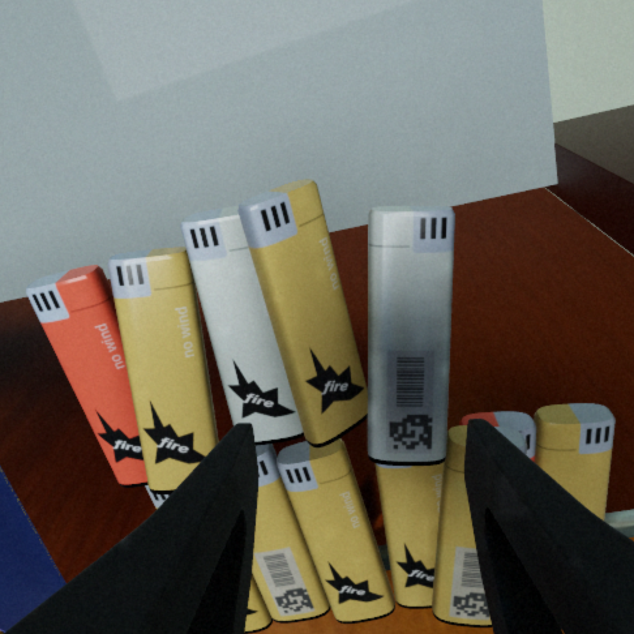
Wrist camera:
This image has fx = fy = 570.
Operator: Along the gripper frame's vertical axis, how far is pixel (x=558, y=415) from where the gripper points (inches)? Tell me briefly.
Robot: It's 2.0 inches down.
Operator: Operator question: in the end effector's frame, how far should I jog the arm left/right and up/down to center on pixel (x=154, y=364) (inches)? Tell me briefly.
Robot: Move 2.4 inches left and 1.1 inches down.
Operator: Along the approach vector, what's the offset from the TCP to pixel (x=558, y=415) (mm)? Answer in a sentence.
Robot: Projected onto the approach axis, the distance from the fingertips to pixel (x=558, y=415) comes to 68 millimeters.
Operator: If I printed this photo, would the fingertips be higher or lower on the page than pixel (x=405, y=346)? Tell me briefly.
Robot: In the photo, the fingertips appear lower than pixel (x=405, y=346).
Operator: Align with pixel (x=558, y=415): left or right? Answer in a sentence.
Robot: Aligning the TCP with pixel (x=558, y=415) requires a shift to the right.
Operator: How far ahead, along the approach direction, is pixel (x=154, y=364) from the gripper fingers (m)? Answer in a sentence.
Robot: Only counting the approach direction, pixel (x=154, y=364) is forward of the fingertip plane by 0.061 meters.
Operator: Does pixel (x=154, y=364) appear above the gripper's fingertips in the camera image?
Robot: Yes.
